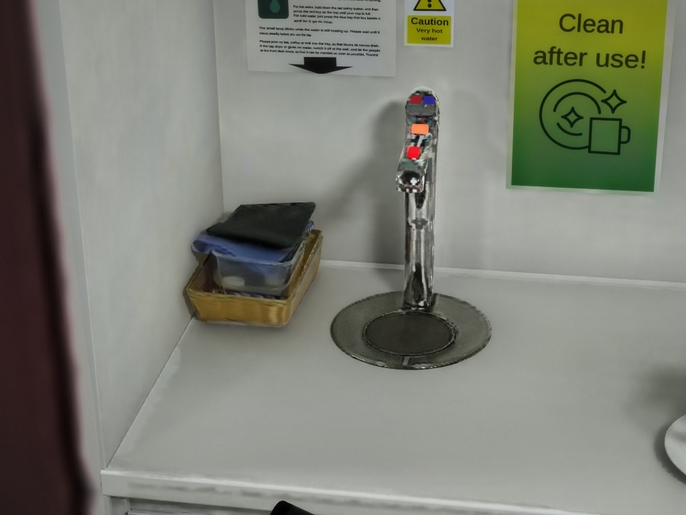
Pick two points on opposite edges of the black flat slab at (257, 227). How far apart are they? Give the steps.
Real span ≈ 13.9 cm
Endpoints: (205, 229), (305, 226)
Apparent span = √((305 - 205)² + (229 - 226)²) = 100 px
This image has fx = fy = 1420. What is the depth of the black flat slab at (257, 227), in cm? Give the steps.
Depth = focal length × real span / apparent span = 1420 × 13.9 / 100 = 197.4 cm
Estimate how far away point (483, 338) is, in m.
1.892
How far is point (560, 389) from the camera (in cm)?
177.9
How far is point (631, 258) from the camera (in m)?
2.031
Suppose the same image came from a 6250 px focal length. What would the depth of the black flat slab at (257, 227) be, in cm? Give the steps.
Depth = focal length × real span / apparent span = 6250 × 13.9 / 100 = 868.8 cm
